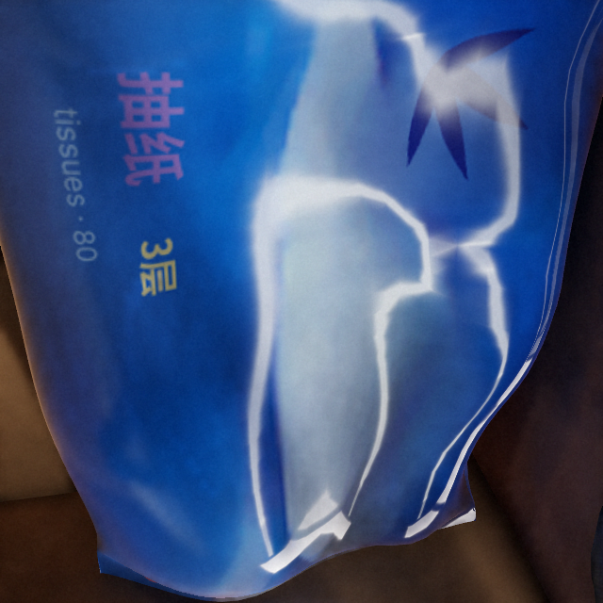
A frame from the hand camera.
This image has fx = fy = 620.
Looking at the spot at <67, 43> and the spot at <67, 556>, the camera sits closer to the spot at <67, 43>.
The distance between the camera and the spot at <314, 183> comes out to 0.10m.
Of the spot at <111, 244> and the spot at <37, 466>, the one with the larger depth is the spot at <37, 466>.
